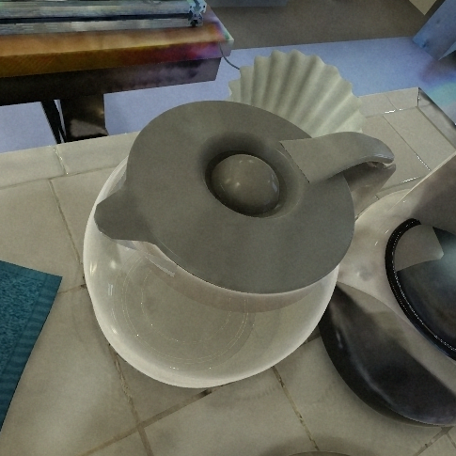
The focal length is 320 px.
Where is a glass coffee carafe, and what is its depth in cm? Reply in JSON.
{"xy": [215, 207], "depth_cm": 12.6}
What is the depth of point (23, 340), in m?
0.228
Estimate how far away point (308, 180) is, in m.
0.143
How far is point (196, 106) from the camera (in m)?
0.155
